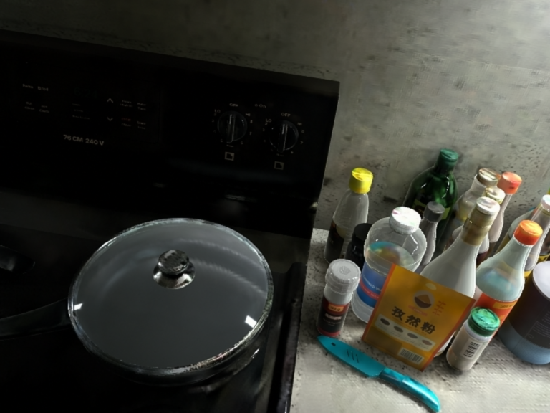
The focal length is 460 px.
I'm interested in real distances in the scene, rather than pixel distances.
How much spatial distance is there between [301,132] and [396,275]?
0.25 m

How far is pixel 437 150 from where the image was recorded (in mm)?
797

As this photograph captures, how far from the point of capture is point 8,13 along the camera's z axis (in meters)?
0.74

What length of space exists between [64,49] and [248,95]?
284 mm

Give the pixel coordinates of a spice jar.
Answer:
[338, 280]

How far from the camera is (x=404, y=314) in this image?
676mm

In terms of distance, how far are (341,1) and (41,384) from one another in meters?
0.66

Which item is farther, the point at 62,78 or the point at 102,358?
the point at 62,78

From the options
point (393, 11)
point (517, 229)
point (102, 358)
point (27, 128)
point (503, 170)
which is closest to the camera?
point (102, 358)

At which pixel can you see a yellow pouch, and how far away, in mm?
(432, 312), 654 mm

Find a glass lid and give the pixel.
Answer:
(205, 292)

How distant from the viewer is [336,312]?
701 millimetres

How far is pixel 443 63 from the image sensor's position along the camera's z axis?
2.307 ft

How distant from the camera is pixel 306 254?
2.616 feet

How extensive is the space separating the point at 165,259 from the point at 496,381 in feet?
1.76

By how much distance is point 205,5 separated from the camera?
0.70 meters

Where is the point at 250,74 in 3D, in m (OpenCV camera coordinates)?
(-0.036, -0.194, 0.684)

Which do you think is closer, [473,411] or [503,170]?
[473,411]

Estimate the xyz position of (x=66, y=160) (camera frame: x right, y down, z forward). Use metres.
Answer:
(-0.361, -0.079, 0.803)

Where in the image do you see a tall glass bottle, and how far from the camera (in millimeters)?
(462, 275), 635 millimeters

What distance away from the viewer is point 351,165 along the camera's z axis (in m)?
0.84
